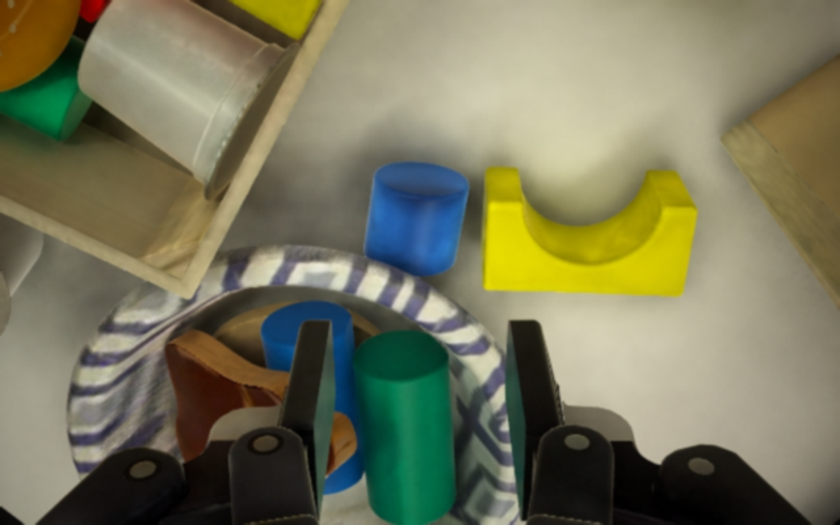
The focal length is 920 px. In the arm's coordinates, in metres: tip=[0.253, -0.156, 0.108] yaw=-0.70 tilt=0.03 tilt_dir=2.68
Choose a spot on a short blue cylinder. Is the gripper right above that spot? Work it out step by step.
Short blue cylinder: pixel (423, 222)
Where the gripper would land: (428, 205)
Error right in the picture: about -0.002 m
Error up in the picture: about -0.006 m
Picture right, in the arm's axes = (cos(yaw), sin(yaw)) = (cos(-0.70), sin(-0.70)) = (0.765, -0.644)
Picture up, in the arm's axes = (-sin(yaw), cos(yaw)) = (0.644, 0.765)
Move = error right * picture right + error up * picture up = -0.002 * (0.765, -0.644) + (-0.006) * (0.644, 0.765) = (-0.005, -0.003) m
New position = tip + move = (0.253, -0.156) + (-0.005, -0.003) = (0.248, -0.159) m
Length of the move = sqrt((-0.005)^2 + (-0.003)^2) = 0.006 m
Lined up (within 0.02 m)? 0.006 < 0.02, so yes
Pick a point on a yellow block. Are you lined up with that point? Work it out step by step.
Yellow block: pixel (643, 264)
Where the gripper would land: (428, 205)
Error right in the picture: about 0.063 m
Error up in the picture: about -0.017 m
Picture right, in the arm's axes = (cos(yaw), sin(yaw)) = (cos(-0.70), sin(-0.70)) = (0.765, -0.644)
Picture up, in the arm's axes = (-sin(yaw), cos(yaw)) = (0.644, 0.765)
Move = error right * picture right + error up * picture up = 0.063 * (0.765, -0.644) + (-0.017) * (0.644, 0.765) = (0.037, -0.054) m
New position = tip + move = (0.253, -0.156) + (0.037, -0.054) = (0.290, -0.210) m
Length of the move = sqrt(0.037^2 + (-0.054)^2) = 0.065 m
Lined up (within 0.02 m)? 0.065 >= 0.02, so no
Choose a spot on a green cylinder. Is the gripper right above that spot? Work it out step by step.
Green cylinder: pixel (406, 484)
Where the gripper would land: (428, 205)
Error right in the picture: about -0.007 m
Error up in the picture: about -0.095 m
Picture right, in the arm's axes = (cos(yaw), sin(yaw)) = (cos(-0.70), sin(-0.70)) = (0.765, -0.644)
Picture up, in the arm's axes = (-sin(yaw), cos(yaw)) = (0.644, 0.765)
Move = error right * picture right + error up * picture up = -0.007 * (0.765, -0.644) + (-0.095) * (0.644, 0.765) = (-0.067, -0.068) m
New position = tip + move = (0.253, -0.156) + (-0.067, -0.068) = (0.186, -0.224) m
Length of the move = sqrt((-0.067)^2 + (-0.068)^2) = 0.095 m
Lined up (within 0.02 m)? 0.095 >= 0.02, so no
